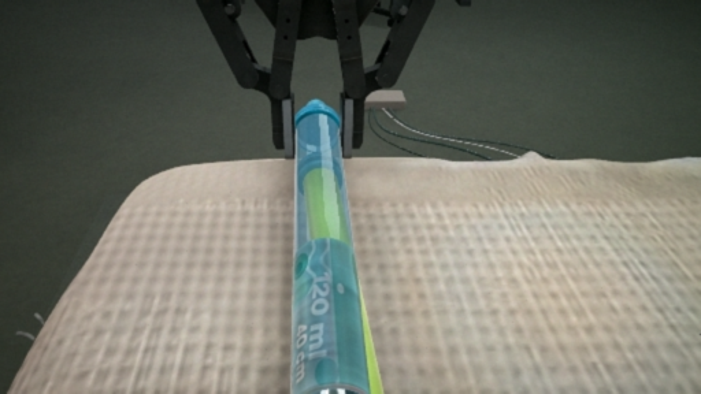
How much distance separates the camera from pixel (x=520, y=279) (centimetres)? -> It's roughly 29.7 centimeters from the lens.
From the camera, how far is pixel (x=151, y=256) (centimetres)? -> Depth: 30.5 centimeters.
i need the depth for pixel (x=288, y=173)
(in centimetres) -> The camera is 38.2 centimeters from pixel (x=288, y=173).
From the camera, how far is pixel (x=511, y=197) (centimetres)? -> Depth: 36.4 centimeters.
Length of the straight line joining pixel (x=151, y=256) and pixel (x=520, y=279) (centimetres)? -> Approximately 19.0 centimeters.
